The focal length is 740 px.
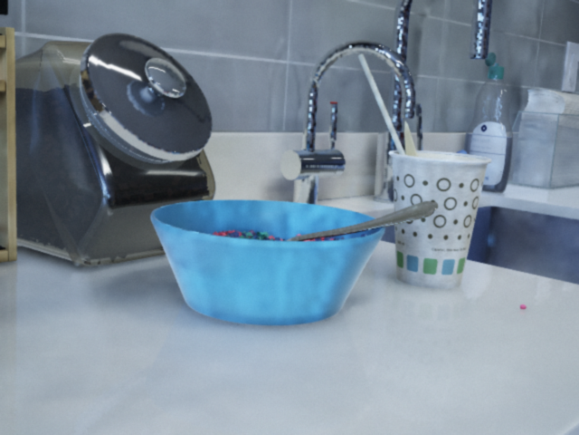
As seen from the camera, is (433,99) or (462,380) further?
(433,99)

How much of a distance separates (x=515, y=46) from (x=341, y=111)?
0.580 m

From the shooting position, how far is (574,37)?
5.769 ft

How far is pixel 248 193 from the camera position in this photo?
3.329 feet

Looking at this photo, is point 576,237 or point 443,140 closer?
point 576,237

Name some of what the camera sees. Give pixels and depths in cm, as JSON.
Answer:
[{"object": "thin beige rod", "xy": [366, 67], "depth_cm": 68.0}, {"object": "soap bottle", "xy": [498, 137], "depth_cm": 134.3}, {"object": "blue bowl", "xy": [206, 284], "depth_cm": 50.8}, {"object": "spoon", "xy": [409, 216], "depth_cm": 54.1}, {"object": "patterned paper cup", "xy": [433, 258], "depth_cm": 63.9}]

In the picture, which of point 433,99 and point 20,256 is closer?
point 20,256

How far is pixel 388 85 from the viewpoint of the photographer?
1.246 m

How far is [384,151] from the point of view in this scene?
3.736 feet

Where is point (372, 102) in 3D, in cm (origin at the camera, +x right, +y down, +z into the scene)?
(13.6, -18.8, 122.0)

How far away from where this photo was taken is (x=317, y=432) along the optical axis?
36.0cm

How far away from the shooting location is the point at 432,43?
132.3 cm

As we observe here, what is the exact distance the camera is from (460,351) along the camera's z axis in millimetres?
491

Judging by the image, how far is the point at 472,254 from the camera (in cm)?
131.8

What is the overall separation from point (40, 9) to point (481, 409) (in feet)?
2.008

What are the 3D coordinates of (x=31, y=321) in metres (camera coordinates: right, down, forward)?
(-0.172, 0.069, 0.496)

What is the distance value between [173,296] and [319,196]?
57.9cm

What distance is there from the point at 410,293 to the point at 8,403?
0.355 meters
